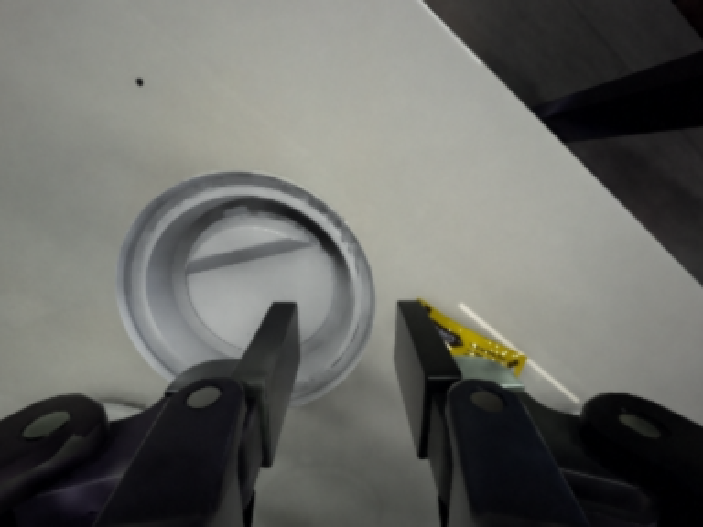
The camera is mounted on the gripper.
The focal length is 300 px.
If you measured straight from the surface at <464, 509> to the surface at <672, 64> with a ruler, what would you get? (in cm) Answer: 69.6 cm
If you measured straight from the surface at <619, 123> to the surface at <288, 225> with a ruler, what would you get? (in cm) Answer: 71.8 cm
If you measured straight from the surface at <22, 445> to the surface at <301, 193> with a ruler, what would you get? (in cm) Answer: 8.2 cm
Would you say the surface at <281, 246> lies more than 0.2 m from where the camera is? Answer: No
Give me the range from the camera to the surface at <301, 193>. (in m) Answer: 0.101 m
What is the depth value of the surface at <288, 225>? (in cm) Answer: 11.3 cm
